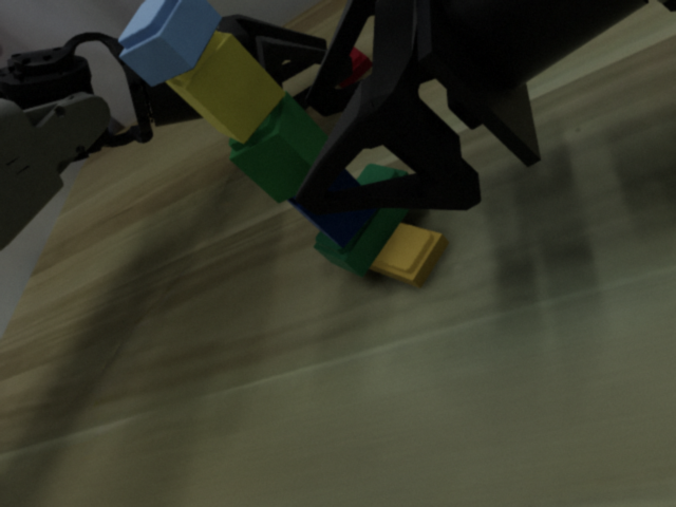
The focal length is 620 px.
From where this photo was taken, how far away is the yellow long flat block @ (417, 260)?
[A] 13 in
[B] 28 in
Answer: A
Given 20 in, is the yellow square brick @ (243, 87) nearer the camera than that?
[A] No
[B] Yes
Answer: B
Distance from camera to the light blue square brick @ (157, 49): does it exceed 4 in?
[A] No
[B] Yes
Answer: B
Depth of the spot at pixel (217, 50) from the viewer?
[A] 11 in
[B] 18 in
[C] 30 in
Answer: A
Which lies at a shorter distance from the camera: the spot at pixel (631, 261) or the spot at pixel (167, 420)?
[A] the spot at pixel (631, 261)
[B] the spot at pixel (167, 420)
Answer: A
